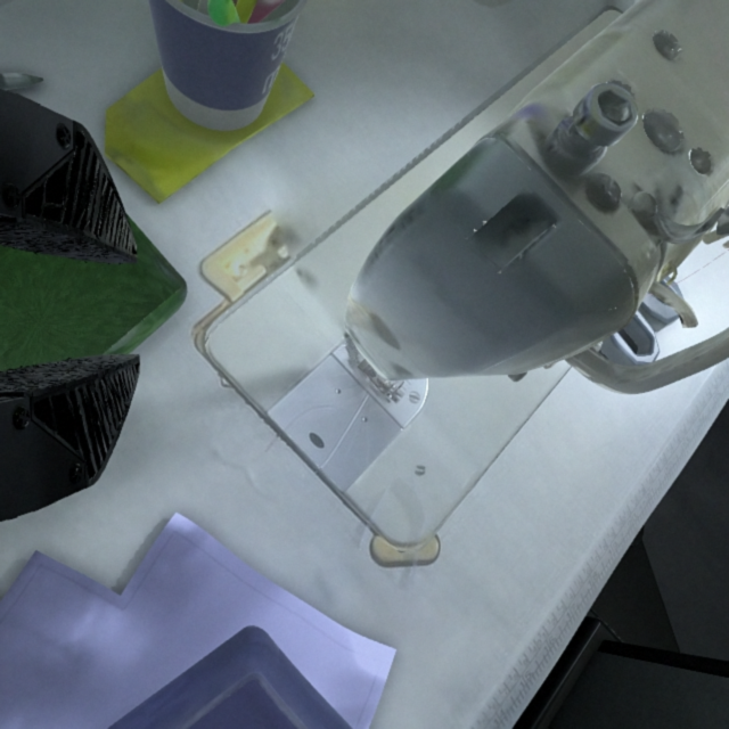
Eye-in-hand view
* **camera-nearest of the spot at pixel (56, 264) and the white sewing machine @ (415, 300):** The white sewing machine @ (415, 300).
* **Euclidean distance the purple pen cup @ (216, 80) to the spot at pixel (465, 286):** 22.1 cm.
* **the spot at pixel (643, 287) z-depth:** 19.7 cm.
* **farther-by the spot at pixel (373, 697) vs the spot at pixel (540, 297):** 14.8 cm.
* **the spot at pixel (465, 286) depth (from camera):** 20.7 cm.
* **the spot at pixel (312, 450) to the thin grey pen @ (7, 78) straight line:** 27.3 cm.
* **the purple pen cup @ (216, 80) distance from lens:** 34.8 cm.
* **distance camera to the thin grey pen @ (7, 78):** 36.6 cm.
